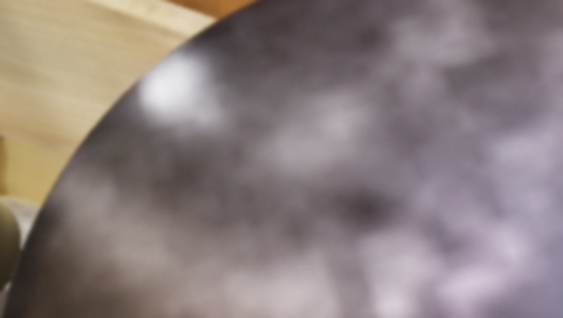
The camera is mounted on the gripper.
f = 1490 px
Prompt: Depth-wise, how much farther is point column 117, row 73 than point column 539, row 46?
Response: around 29.3 centimetres

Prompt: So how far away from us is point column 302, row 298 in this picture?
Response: around 9.1 centimetres

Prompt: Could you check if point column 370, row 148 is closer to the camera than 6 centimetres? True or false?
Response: false

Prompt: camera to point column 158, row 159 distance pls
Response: around 9.7 centimetres

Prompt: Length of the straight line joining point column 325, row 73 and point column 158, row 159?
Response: around 1.2 centimetres

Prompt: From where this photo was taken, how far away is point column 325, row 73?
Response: around 9.8 centimetres

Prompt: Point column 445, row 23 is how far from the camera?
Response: around 9.9 centimetres

